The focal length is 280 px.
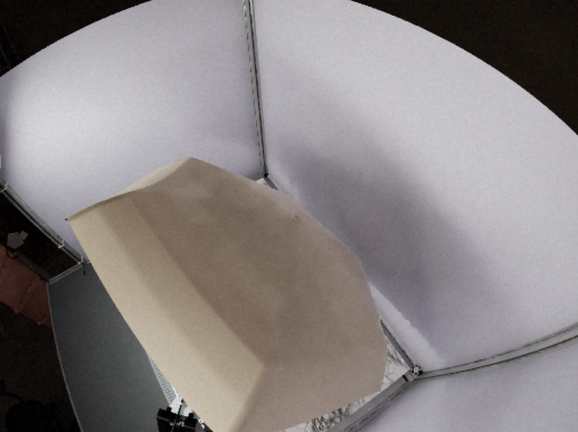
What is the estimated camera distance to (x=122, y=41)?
641mm

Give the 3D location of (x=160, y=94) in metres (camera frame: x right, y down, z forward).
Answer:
(-0.442, -0.427, 0.855)

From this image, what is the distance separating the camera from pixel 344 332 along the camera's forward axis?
491 millimetres

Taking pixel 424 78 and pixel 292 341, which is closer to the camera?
pixel 292 341

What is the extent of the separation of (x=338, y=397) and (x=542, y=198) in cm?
50.1

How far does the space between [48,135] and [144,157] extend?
39.9 centimetres

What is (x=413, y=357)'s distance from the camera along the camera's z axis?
932 mm

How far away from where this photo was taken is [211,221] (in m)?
0.480

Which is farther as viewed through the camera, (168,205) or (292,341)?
(168,205)

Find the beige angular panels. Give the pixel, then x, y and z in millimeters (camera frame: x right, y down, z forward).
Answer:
[280, 299], at (-13, 131, 432)

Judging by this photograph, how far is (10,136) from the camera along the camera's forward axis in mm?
576

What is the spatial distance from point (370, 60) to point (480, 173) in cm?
32.1

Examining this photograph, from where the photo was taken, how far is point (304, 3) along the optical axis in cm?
58.6

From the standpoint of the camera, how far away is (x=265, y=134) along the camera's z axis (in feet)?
4.092

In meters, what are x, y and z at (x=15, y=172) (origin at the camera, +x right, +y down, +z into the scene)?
(-0.957, -0.162, 0.657)

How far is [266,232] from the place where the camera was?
1.777ft

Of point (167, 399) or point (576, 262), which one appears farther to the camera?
point (167, 399)

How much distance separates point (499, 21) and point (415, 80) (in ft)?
5.435
